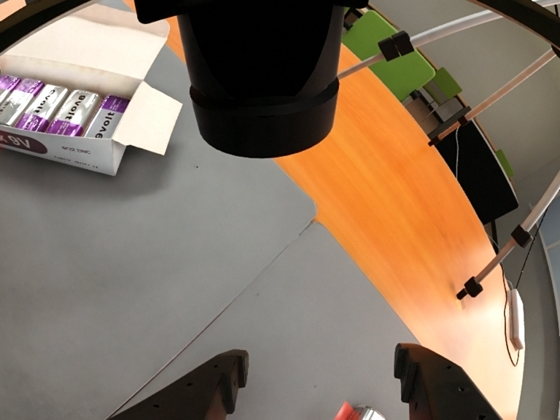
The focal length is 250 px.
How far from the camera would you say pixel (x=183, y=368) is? Approximately 0.107 m.
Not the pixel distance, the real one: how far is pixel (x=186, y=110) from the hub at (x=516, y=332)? Approximately 0.765 m.
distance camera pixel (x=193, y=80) Approximately 0.017 m.
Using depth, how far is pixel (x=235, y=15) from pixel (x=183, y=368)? Approximately 0.142 m.
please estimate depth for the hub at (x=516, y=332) Approximately 0.364 m.
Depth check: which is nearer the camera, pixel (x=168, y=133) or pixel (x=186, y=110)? Pixel (x=168, y=133).
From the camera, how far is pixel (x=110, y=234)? Approximately 0.118 m.
